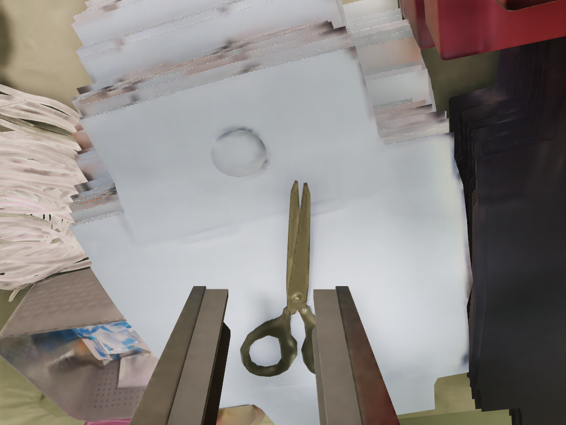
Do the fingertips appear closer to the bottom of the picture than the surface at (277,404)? no
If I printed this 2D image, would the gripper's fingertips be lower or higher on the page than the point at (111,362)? higher
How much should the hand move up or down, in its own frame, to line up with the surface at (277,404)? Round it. down by 0.18 metres
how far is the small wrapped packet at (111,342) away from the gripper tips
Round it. 0.32 metres
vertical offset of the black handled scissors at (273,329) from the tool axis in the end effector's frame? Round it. down by 0.07 metres
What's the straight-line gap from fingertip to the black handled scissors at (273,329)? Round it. 0.12 metres
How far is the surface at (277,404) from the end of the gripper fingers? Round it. 0.22 metres
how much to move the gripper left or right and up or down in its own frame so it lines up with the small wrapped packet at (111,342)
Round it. left by 0.15 metres, down by 0.18 metres
